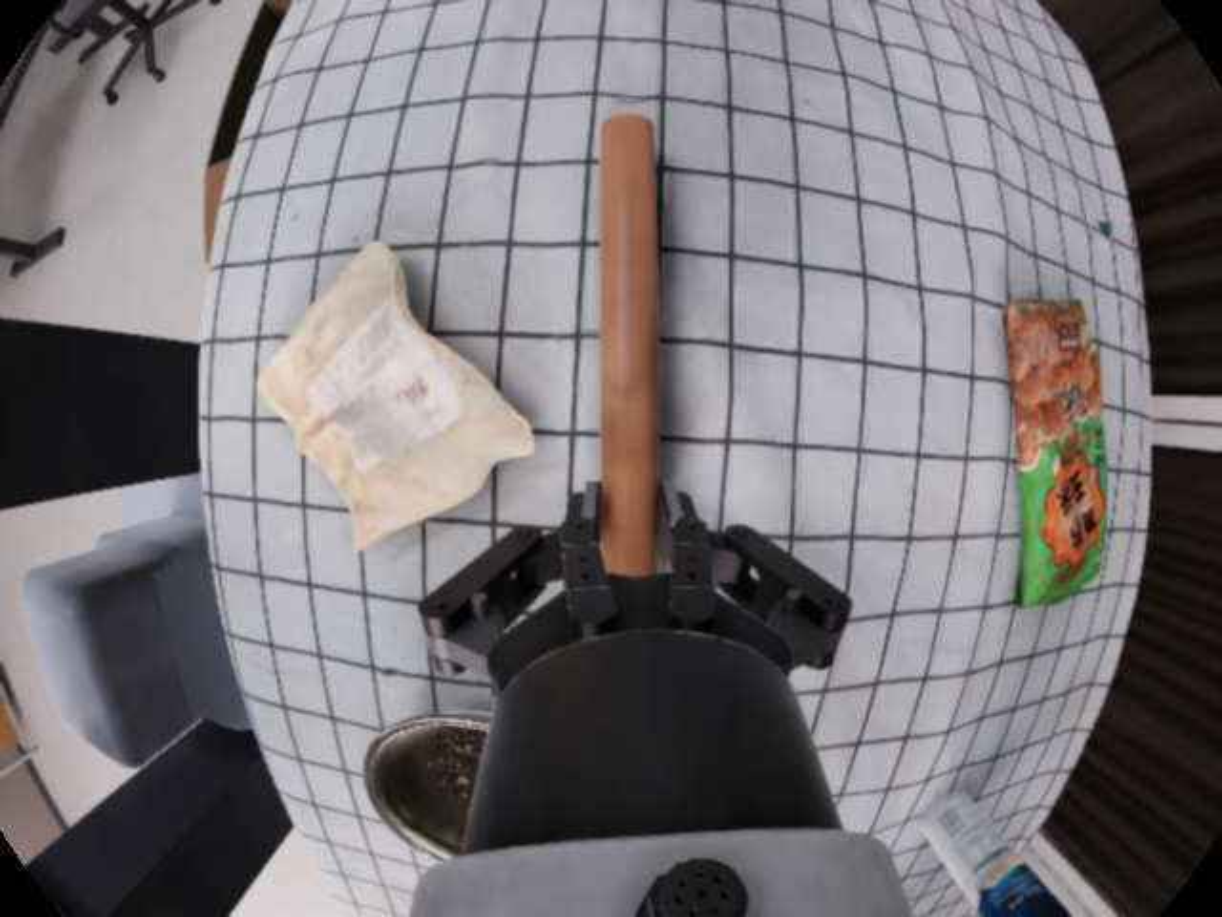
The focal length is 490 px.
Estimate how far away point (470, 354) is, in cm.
23.4
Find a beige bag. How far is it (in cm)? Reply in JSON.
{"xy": [371, 365], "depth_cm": 20.4}
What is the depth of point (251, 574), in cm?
24.1
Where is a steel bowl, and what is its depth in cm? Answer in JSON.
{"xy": [394, 746], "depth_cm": 21.8}
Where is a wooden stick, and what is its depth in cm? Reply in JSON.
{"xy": [623, 316], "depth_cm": 19.8}
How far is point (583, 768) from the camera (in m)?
0.064
